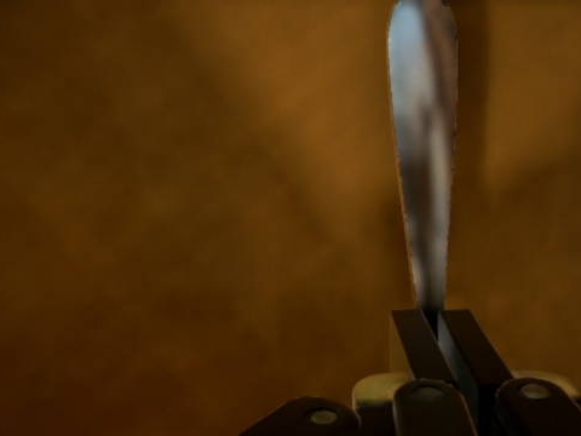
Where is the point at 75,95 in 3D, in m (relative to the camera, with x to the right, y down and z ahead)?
(-0.053, -0.030, 0.181)

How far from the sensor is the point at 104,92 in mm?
183

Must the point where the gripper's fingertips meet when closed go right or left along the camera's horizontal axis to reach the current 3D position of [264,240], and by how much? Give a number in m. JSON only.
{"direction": "left", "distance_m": 0.039}

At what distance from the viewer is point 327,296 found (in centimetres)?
20.3

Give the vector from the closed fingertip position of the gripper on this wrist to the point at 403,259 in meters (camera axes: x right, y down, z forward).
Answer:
(0.000, -0.018, 0.042)

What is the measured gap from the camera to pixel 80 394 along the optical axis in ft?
0.613

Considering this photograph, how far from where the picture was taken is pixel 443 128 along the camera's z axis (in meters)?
0.164

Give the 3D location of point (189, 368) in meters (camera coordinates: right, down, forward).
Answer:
(-0.027, 0.040, 0.194)

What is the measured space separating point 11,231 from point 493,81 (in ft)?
0.455

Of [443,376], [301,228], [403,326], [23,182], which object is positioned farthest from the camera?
[301,228]

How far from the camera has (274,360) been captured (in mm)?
200

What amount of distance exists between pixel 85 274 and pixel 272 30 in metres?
0.080

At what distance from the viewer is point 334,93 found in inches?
7.84

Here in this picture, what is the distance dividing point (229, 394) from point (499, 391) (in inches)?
3.68

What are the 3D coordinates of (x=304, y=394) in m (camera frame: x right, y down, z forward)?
(0.004, 0.049, 0.203)

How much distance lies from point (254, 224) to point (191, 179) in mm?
21

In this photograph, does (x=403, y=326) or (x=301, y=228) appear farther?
(x=301, y=228)

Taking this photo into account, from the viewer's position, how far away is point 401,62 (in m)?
0.164

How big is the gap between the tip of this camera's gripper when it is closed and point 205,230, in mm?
66

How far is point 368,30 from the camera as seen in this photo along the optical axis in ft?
0.658

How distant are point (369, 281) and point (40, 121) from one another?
9.7 centimetres

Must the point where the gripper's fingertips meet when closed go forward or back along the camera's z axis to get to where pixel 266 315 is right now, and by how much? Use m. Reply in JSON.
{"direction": "forward", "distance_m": 0.032}

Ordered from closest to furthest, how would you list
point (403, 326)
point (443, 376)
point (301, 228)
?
point (443, 376) → point (403, 326) → point (301, 228)

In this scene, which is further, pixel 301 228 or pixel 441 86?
pixel 301 228

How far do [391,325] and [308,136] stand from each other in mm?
61

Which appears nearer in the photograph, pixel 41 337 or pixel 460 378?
pixel 460 378

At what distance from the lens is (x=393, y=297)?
20.9cm
